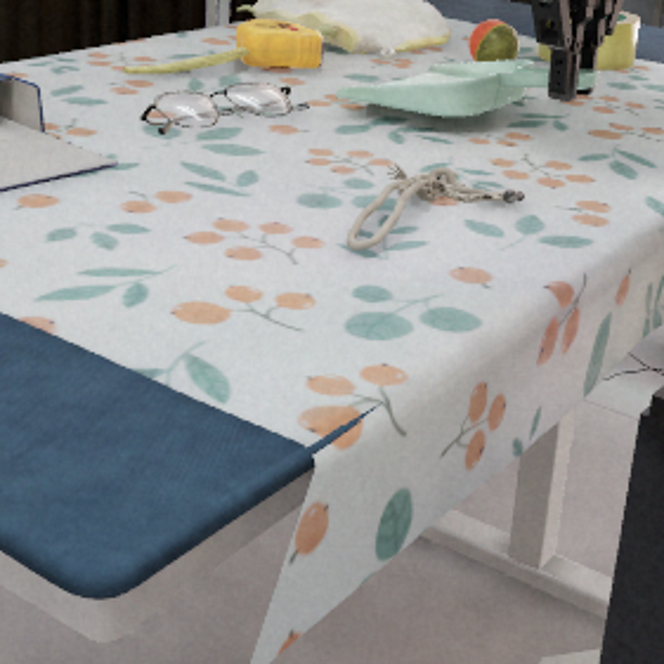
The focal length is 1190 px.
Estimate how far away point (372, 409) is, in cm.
52.8
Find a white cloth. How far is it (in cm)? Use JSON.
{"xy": [339, 12], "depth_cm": 123.3}
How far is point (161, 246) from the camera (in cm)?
68.1
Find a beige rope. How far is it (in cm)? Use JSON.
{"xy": [402, 185], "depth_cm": 76.9}
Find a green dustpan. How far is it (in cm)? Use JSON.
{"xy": [476, 86], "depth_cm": 93.3}
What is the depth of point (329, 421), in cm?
51.2
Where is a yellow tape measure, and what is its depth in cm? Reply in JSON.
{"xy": [294, 50], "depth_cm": 110.0}
